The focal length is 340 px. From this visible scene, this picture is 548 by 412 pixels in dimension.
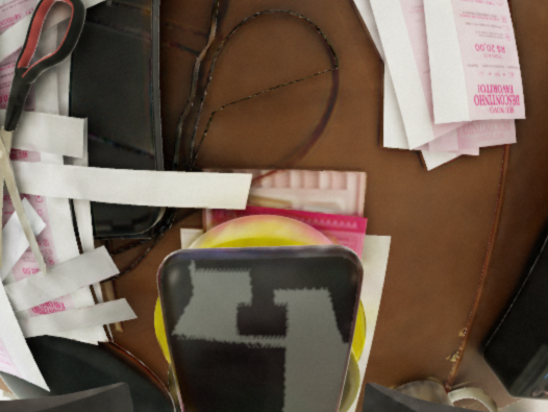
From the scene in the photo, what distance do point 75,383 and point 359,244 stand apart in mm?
289

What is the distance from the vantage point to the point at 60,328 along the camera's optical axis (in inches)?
8.82

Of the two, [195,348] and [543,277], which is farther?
[543,277]

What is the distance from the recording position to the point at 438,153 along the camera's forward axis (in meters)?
0.213

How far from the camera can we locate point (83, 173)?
18.9 centimetres

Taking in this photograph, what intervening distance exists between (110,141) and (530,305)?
343 millimetres

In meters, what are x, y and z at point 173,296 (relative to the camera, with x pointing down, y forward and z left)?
(0.034, 0.120, 0.038)

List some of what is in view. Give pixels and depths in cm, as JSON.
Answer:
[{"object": "pink white coupons", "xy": [406, 15], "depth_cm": 18.4}, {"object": "white paper offcut", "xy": [199, 192], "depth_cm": 20.6}, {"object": "black handled scissors", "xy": [21, 69], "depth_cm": 16.0}]

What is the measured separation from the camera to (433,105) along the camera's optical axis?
19.4cm

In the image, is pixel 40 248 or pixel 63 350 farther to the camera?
pixel 63 350

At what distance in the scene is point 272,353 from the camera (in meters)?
0.126

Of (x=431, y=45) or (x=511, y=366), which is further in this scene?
(x=511, y=366)

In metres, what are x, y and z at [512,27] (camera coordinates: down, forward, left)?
(-0.134, 0.181, -0.174)

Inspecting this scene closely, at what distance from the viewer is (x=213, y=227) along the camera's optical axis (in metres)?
0.226

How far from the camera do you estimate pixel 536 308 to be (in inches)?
8.31

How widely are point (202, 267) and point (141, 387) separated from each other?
22.0 centimetres

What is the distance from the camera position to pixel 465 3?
177mm

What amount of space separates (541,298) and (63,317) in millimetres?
389
